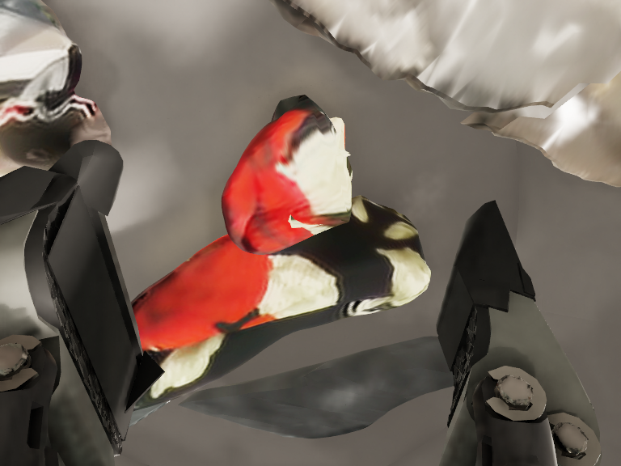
1. Tell me if the dark grey fabric scrap at pixel (309, 402) is nearer to the camera than 300 mm.
(A) Yes (B) No
A
2. need distance the dark grey fabric scrap at pixel (309, 402) to the small patterned fabric scrap at pixel (298, 179)
(A) 389 mm (B) 188 mm (C) 91 mm
C
3. Need depth of the small patterned fabric scrap at pixel (298, 179) from the camera.
(A) 818 mm (B) 467 mm (C) 266 mm (D) 152 mm
D
